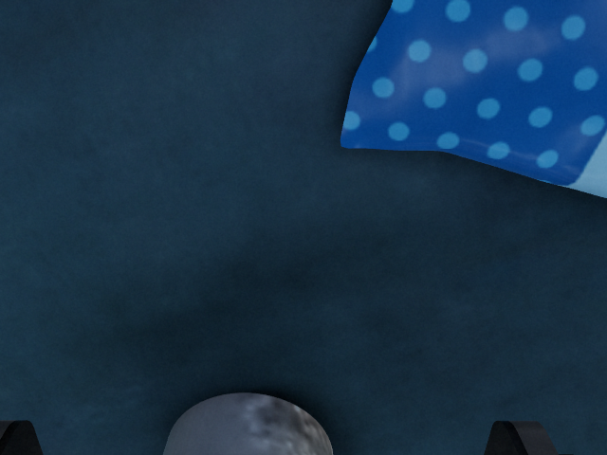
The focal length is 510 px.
[request] Find the distance between the spot at pixel column 103, row 112 and the camera. Give it in centimeters.
[reply] 12.6 cm, roughly.
[request] Which has the lower depth value, the spot at pixel column 48, row 217 or the spot at pixel column 557, row 83?
[reply] The spot at pixel column 557, row 83, I think.
[request] What's the camera depth reading for the spot at pixel column 47, row 33? Give it in centimeters.
[reply] Maybe 11.8 cm.
[request] does the camera sit more than 20 cm from the spot at pixel column 568, row 3
Answer yes or no.
[reply] No.
[request] I need to know which is nearer the camera, the spot at pixel column 514, row 4 or the spot at pixel column 498, row 227.
[reply] The spot at pixel column 514, row 4 sits closer.
[request] Taking depth into account, what's the distance between the spot at pixel column 568, row 3 and the spot at pixel column 498, row 227? Give it in centimeters.
[reply] approx 5.8 cm
